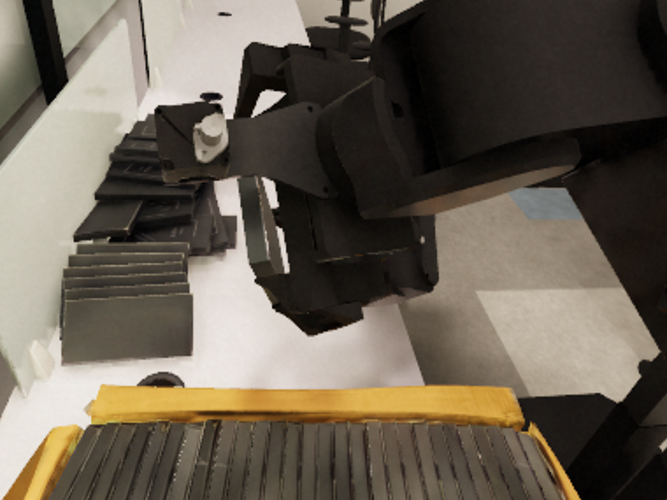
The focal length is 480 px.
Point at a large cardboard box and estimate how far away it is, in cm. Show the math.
Position in the image: (123, 406)
Edges: (89, 401), (520, 409)
Size in pixels = √((520 - 89)² + (409 - 401)²) = 431 px
Physical size ≈ 41.4 cm
Distance from the camera = focal length · physical size / size in pixels = 480 · 41.4 / 431 = 46.1 cm
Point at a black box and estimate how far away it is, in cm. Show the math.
Position in the image: (114, 334)
Edges: (63, 333), (192, 325)
Size in pixels = √((192 - 63)² + (333 - 325)²) = 129 px
Physical size ≈ 18.4 cm
Distance from the camera = focal length · physical size / size in pixels = 480 · 18.4 / 129 = 68.5 cm
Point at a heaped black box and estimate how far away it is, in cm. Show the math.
Position in the image: (123, 190)
Edges: (96, 188), (179, 188)
Size in pixels = 179 - 96 = 83 px
Physical size ≈ 15.6 cm
Distance from the camera = focal length · physical size / size in pixels = 480 · 15.6 / 83 = 90.2 cm
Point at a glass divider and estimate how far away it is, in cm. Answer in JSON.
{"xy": [21, 207], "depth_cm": 61.8}
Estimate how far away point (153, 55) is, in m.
1.50
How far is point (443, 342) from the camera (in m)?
1.68
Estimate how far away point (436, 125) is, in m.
0.18
